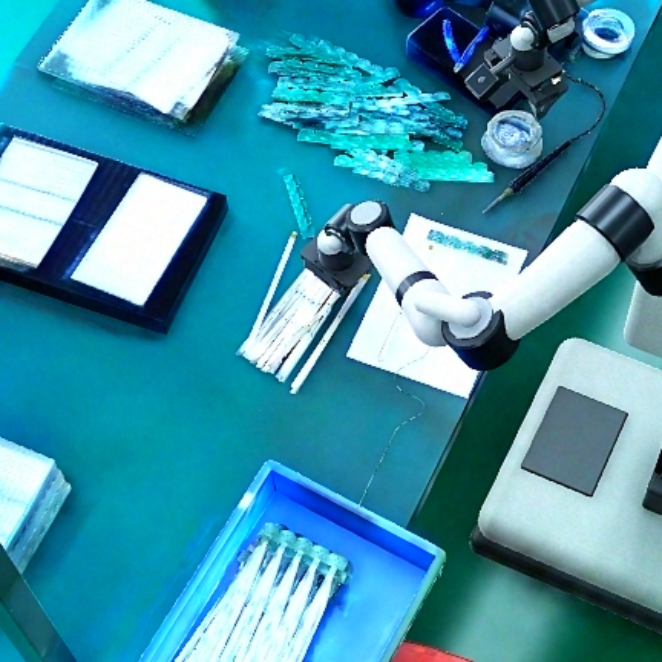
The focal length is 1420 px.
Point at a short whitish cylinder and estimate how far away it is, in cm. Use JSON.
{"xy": [521, 154], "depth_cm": 241.5}
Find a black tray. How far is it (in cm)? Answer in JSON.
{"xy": [92, 210], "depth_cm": 229.3}
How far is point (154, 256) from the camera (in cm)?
224.0
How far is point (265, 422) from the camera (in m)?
2.150
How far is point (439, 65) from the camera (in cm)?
246.8
